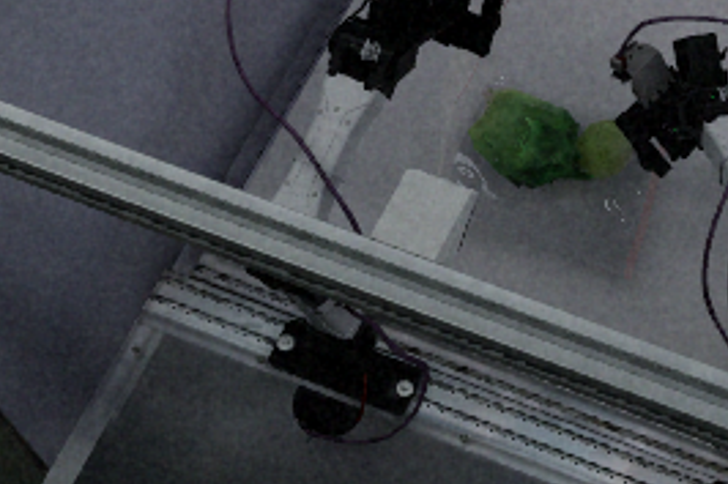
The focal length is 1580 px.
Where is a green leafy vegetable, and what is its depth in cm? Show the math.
Position in the image: (518, 129)
Opposite edges: (476, 121), (577, 162)
Apparent span = √((577 - 476)² + (162 - 121)²) = 109 px
True span ≈ 15.6 cm
Distance = focal length × true span / apparent span = 1580 × 15.6 / 109 = 226.1 cm
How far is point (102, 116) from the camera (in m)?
1.861
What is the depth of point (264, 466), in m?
2.059
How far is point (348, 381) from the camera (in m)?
2.079
